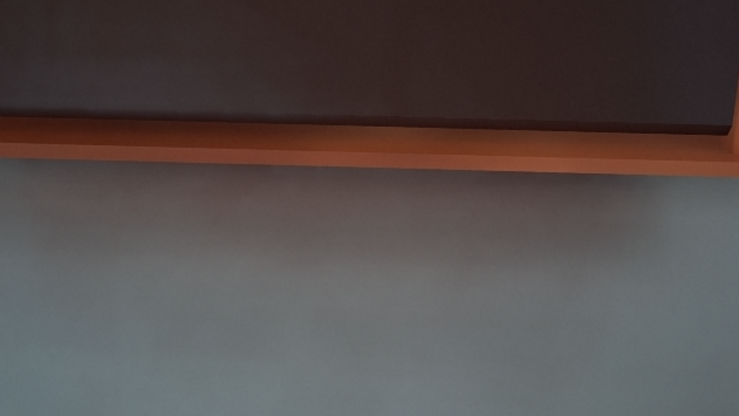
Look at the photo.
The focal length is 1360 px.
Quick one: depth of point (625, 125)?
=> 0.105 m
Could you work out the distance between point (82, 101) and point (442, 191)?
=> 0.037 m
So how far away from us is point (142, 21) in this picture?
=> 0.102 m
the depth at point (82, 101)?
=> 0.104 m
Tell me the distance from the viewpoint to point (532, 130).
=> 0.109 m
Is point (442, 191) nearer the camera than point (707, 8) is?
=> no
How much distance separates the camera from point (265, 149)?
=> 0.104 m
